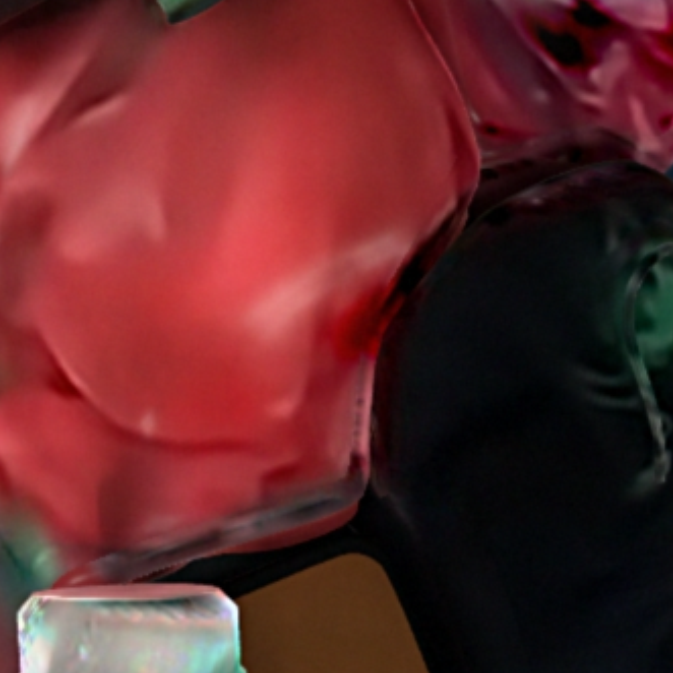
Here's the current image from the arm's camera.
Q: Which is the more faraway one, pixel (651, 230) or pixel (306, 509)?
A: Pixel (306, 509)
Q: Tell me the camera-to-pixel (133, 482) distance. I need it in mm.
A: Approx. 126 millimetres
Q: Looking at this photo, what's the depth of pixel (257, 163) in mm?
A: Approx. 123 millimetres
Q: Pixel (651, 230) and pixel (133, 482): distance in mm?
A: Approx. 105 millimetres
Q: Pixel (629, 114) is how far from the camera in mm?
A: Approx. 129 millimetres
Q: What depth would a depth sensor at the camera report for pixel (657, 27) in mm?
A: Approx. 118 millimetres
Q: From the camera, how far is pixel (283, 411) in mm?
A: Approx. 130 millimetres
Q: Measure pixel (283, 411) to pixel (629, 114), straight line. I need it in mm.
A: Approx. 93 millimetres
